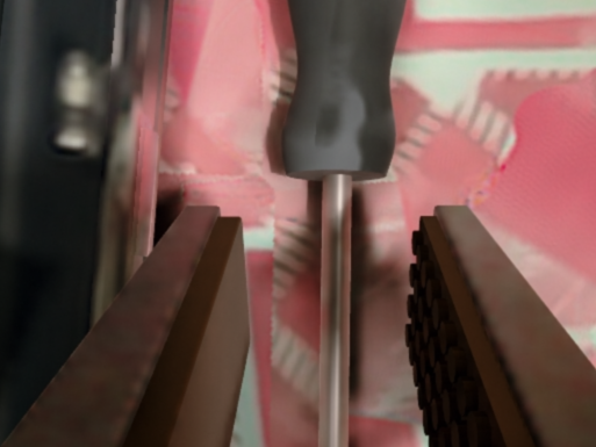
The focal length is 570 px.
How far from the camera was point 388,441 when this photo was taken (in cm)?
10.7

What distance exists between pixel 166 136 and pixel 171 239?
0.057 m

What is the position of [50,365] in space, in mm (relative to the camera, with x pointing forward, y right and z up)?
(90, -38, -22)

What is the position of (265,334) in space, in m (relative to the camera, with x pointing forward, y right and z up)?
(0.111, -0.006, -0.022)

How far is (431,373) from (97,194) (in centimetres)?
6.1

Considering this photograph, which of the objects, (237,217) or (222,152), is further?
(222,152)

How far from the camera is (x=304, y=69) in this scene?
9.7cm

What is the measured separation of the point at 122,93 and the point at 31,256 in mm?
30

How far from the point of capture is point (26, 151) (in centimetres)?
9.2

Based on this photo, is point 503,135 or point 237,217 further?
point 503,135

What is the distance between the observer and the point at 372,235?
110 mm

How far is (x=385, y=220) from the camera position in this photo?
11.0 cm

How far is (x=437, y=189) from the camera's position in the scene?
0.109m

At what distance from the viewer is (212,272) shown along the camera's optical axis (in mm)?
60

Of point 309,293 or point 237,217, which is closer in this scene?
point 237,217

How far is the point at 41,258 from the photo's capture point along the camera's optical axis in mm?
90

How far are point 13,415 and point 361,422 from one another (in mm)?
59

